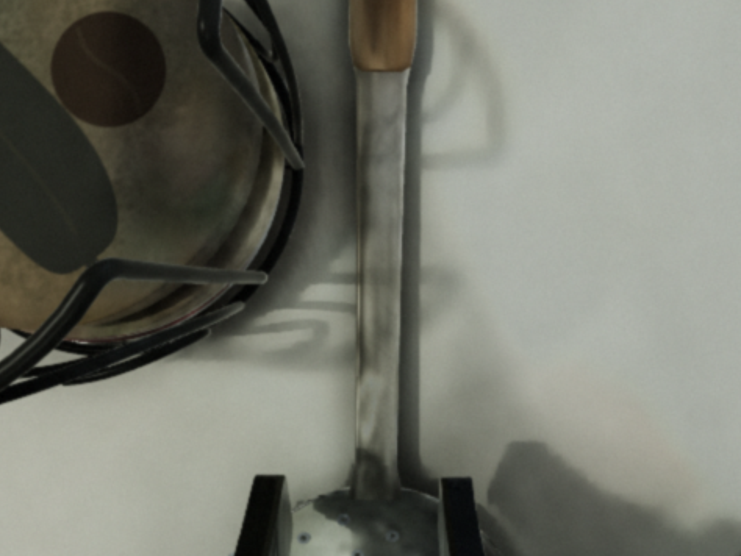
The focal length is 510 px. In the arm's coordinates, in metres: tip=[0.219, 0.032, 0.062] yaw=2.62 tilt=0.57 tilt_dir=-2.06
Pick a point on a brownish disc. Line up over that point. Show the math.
Brownish disc: pixel (235, 253)
Going straight down, the gripper lands at: (369, 474)
Error right in the picture ≈ -0.033 m
Error up in the picture ≈ 0.059 m
Picture right, in the arm's axes = (cos(yaw), sin(yaw)) = (cos(2.62), sin(2.62)) = (-0.867, 0.498)
Picture up, in the arm's axes = (-sin(yaw), cos(yaw)) = (-0.498, -0.867)
Move = error right * picture right + error up * picture up = -0.033 * (-0.867, 0.498) + 0.059 * (-0.498, -0.867) = (-0.001, -0.068) m
New position = tip + move = (0.219, 0.032) + (-0.001, -0.068) = (0.218, -0.036) m
Distance to move = sqrt((-0.001)^2 + (-0.068)^2) = 0.068 m
Lined up before moving (within 0.02 m)? 0.068 >= 0.02, so no
